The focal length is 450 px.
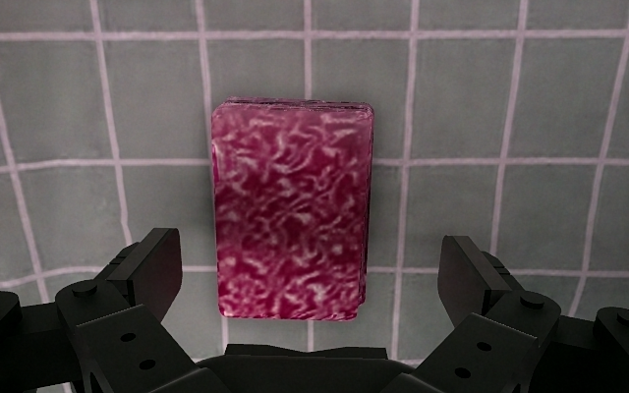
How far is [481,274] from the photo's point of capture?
115 millimetres

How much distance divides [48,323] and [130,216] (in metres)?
0.092

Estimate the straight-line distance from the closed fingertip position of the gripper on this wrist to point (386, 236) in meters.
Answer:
0.045

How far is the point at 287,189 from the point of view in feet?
0.559

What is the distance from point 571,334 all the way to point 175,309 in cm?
15.7

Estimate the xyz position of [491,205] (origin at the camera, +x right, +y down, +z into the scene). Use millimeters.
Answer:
(72, 4, 181)

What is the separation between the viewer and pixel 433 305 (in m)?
0.197

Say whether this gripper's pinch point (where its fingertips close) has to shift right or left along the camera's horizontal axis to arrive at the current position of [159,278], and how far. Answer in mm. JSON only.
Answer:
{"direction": "left", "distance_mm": 43}

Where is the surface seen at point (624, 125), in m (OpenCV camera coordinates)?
(0.118, -0.027, 0.170)

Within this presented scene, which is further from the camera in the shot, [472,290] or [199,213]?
[199,213]

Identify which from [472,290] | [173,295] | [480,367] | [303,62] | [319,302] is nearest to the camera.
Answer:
[480,367]

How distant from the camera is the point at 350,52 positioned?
16.4 cm

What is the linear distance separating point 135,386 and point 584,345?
0.088 metres

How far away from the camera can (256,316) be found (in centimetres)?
18.8

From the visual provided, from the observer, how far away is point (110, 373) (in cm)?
6.8

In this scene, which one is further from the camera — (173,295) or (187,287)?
(187,287)

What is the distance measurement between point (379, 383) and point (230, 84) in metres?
0.126

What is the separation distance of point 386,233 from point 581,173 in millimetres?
80

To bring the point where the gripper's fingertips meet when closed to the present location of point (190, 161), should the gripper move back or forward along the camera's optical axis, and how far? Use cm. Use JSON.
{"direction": "forward", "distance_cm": 2.6}

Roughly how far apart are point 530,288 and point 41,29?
0.218 m

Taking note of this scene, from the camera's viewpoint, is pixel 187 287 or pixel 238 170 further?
pixel 187 287

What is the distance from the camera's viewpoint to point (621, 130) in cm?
17.0

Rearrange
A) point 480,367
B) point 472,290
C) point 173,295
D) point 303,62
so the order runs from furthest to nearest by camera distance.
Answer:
1. point 303,62
2. point 173,295
3. point 472,290
4. point 480,367

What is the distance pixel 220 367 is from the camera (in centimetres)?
7.9

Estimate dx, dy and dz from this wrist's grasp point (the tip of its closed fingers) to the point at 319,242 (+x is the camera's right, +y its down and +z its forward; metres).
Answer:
(0.003, 0.000, 0.025)

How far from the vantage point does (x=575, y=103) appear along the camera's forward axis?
0.550 feet

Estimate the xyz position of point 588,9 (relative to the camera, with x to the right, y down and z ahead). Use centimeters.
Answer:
(9.7, -6.6, 15.7)
